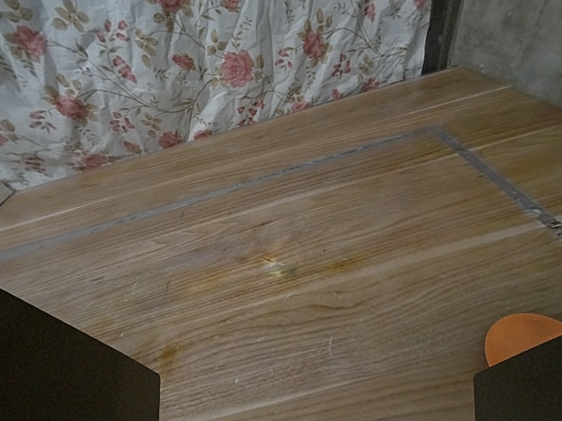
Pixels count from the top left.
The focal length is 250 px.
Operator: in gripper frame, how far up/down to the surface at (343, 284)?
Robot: down by 2 inches
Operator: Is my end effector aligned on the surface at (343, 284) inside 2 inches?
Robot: no
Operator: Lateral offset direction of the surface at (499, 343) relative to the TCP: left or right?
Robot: right
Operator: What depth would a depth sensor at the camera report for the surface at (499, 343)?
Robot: 8 inches
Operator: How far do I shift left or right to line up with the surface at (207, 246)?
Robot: left by 6 inches
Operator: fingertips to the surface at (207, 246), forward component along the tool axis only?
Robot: 14 inches
